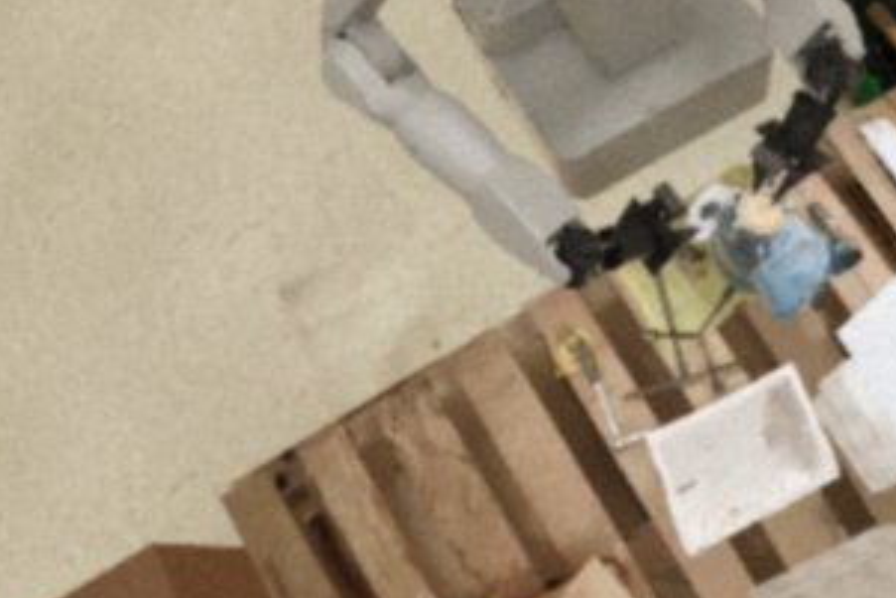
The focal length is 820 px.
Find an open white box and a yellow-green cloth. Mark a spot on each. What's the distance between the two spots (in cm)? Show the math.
Open white box: pixel (706, 480), depth ≈ 123.3 cm
Yellow-green cloth: pixel (701, 296), depth ≈ 131.3 cm
Offset in the image plane ≈ 28.8 cm
Depth offset = 131.3 − 123.3 = 8.0 cm
Distance = √(offset in the image plane² + depth offset²) = √(28.8² + 8.0²) = 29.9 cm
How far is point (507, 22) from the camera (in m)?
1.451
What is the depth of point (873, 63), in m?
1.591
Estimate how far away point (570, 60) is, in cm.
151.4
